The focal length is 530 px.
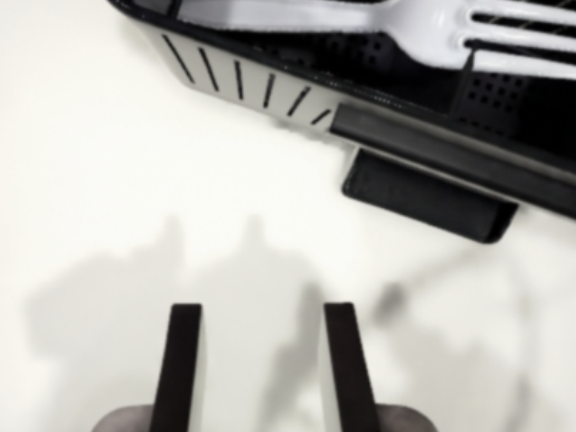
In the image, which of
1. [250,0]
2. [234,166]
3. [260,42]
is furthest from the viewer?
[234,166]

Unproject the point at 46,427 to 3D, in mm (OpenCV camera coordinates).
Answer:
(-117, 102, 247)

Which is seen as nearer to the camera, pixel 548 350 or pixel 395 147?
pixel 395 147

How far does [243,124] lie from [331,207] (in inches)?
2.18

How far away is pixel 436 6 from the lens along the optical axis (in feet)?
0.43

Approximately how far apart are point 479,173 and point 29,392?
0.22m

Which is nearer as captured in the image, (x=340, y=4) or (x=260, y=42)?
(x=340, y=4)

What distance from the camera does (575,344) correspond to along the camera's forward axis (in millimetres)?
258

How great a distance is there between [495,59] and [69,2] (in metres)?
0.18

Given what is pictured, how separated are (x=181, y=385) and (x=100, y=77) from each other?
0.563 feet

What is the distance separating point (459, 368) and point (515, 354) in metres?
0.03

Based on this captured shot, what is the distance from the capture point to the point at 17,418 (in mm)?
245

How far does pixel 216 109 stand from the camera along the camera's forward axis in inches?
9.30

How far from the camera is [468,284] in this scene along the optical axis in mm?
252

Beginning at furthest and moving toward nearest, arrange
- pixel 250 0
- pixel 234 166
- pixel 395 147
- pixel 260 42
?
pixel 234 166
pixel 260 42
pixel 250 0
pixel 395 147

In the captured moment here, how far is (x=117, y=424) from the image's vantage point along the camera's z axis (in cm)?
9.9

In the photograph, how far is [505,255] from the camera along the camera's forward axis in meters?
0.25

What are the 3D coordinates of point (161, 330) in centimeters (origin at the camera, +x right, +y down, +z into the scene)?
(-6.0, 5.4, 24.5)

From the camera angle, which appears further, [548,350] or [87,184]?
[548,350]

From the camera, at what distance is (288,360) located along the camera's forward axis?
251 mm

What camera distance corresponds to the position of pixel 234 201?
0.24 m

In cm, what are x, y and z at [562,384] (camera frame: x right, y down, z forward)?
(13.2, 8.1, 26.0)

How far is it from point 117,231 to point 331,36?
5.02 inches
